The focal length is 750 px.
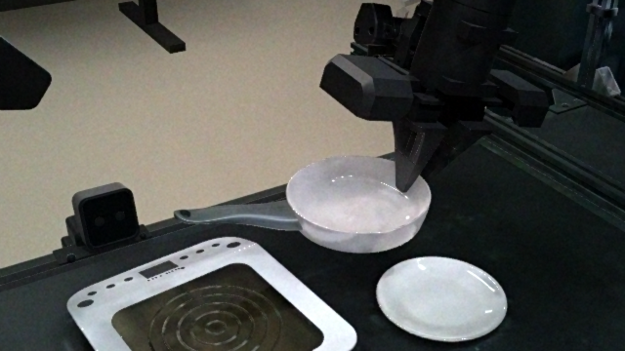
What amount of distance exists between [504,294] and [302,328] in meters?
0.17

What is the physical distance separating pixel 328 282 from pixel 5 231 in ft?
5.28

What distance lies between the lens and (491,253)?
2.113ft

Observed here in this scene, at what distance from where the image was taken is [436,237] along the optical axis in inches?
26.12

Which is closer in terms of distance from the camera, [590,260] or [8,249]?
[590,260]

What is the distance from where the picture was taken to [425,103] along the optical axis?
531 mm

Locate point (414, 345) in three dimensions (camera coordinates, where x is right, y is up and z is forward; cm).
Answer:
(7.4, -12.4, 54.6)

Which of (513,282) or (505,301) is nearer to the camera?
(505,301)

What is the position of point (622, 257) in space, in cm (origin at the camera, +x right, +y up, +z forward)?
(26.4, -7.0, 63.9)

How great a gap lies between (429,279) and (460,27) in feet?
0.68

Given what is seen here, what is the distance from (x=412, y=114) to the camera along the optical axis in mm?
539

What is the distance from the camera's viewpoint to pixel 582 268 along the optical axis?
2.054ft

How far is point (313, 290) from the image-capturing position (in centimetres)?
60.0

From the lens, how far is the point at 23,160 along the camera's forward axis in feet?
7.61

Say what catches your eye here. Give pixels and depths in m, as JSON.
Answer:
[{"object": "frying pan", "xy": [332, 193], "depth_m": 0.607}, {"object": "white round plate", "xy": [470, 314], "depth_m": 0.572}]

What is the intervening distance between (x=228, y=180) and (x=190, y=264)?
1653mm

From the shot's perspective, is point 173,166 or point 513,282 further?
point 173,166

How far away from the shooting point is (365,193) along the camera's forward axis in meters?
0.61
